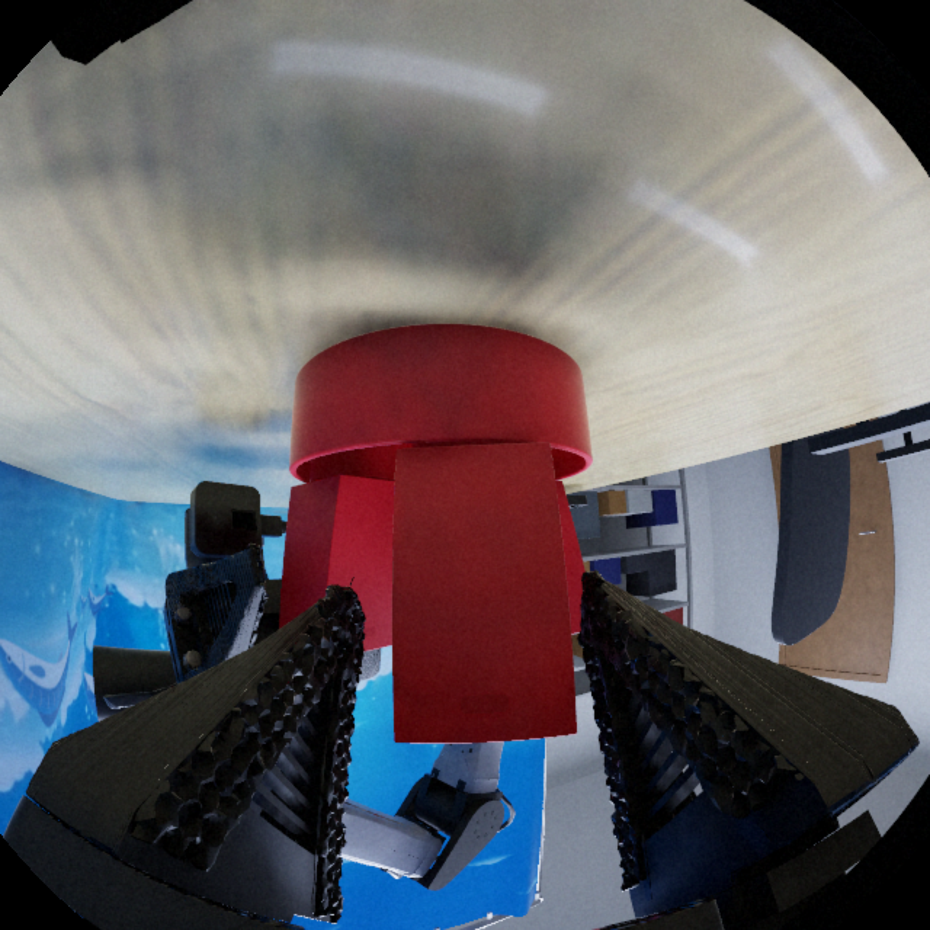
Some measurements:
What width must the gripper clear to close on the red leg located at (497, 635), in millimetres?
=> My estimate is 35 millimetres.
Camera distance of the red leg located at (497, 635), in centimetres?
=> I'd estimate 7 centimetres.
